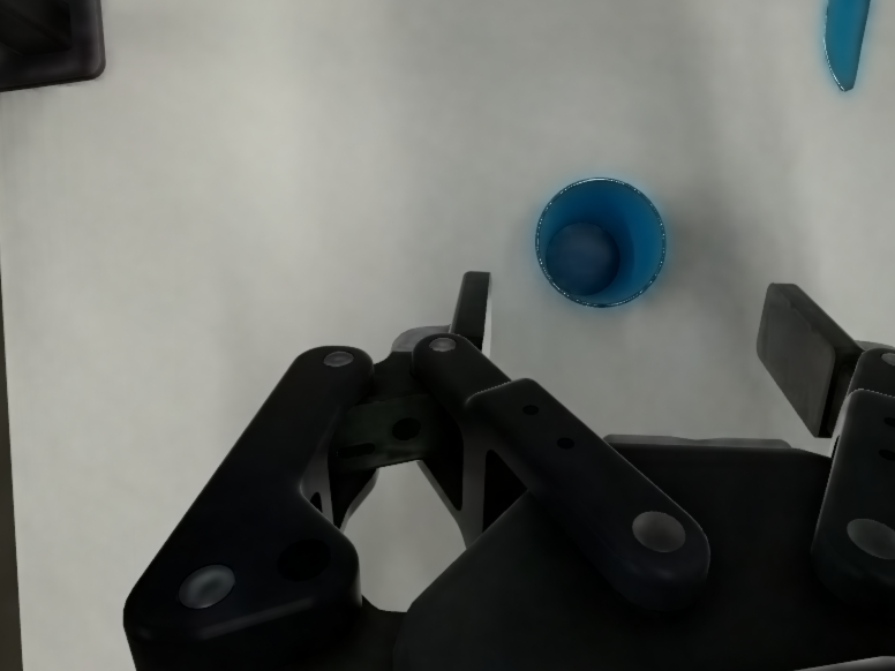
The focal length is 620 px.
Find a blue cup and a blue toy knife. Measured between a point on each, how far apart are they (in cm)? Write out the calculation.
Blue cup: pixel (577, 251), depth: about 24.4 cm
Blue toy knife: pixel (855, 10), depth: about 25.6 cm
Offset across the image: about 15.2 cm
Depth offset = 25.6 - 24.4 = 1.2 cm
Straight-line distance = sqrt(offset across the image^2 + depth offset^2) = sqrt(15.2^2 + 1.2^2) = 15.2 cm
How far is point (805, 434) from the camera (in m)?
0.242
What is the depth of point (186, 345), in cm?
24.2
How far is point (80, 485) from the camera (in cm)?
23.6
